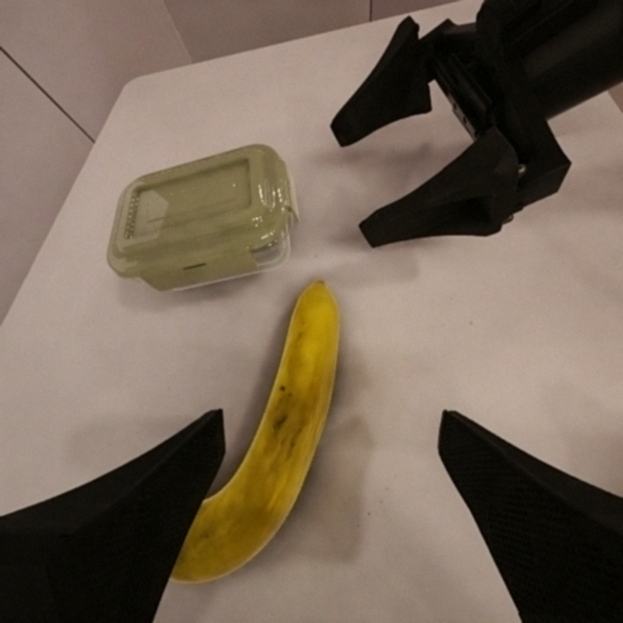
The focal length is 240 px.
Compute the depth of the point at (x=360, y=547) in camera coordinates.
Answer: Approximately 5.4 inches
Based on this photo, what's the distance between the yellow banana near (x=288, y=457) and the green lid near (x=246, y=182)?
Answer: Approximately 7.1 inches
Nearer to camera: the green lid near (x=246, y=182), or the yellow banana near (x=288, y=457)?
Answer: The yellow banana
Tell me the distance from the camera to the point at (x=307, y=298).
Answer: Approximately 6.4 inches
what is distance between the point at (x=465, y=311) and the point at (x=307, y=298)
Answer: Approximately 4.5 inches
